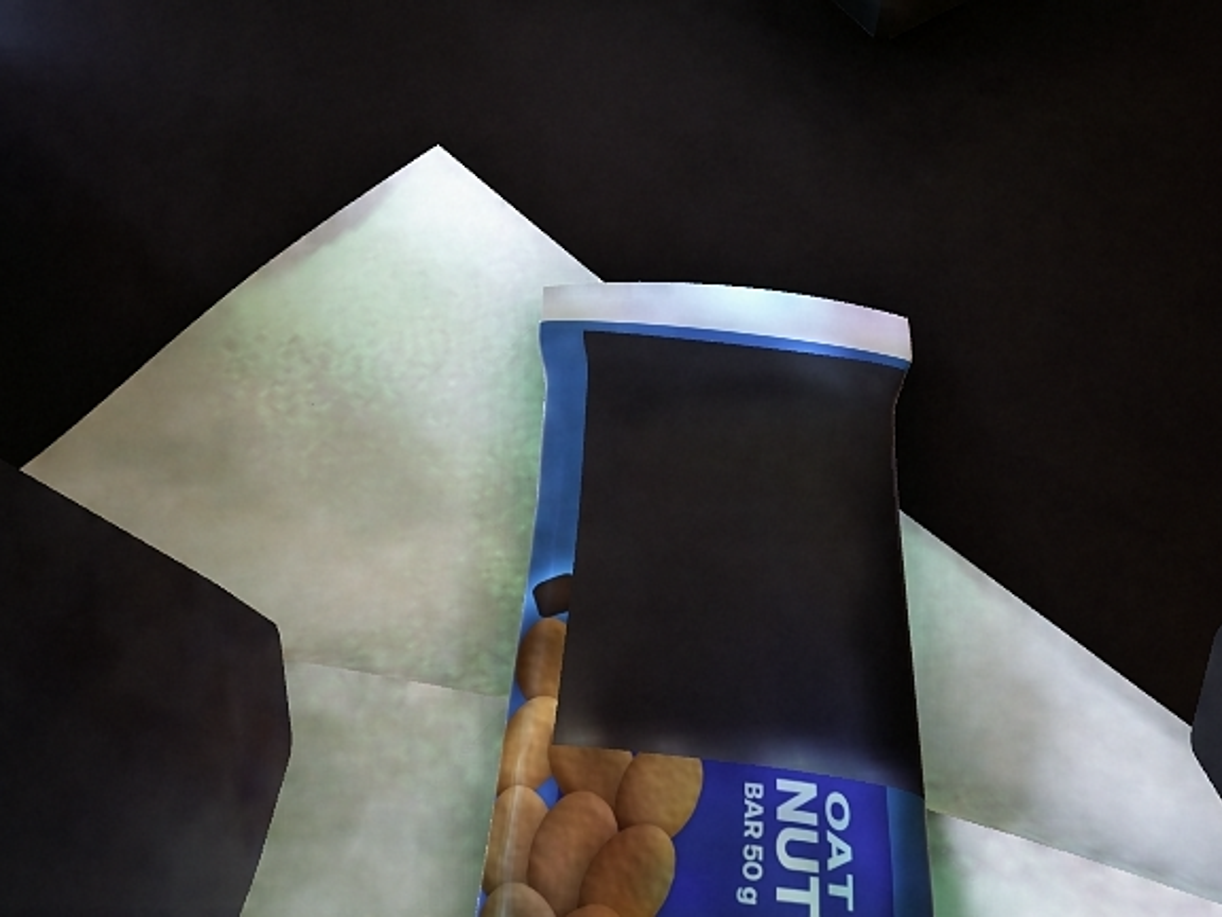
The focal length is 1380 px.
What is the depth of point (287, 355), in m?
0.195
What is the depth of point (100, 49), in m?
0.233
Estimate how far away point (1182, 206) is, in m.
0.211
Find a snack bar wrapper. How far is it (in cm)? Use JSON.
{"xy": [707, 718], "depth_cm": 14.4}
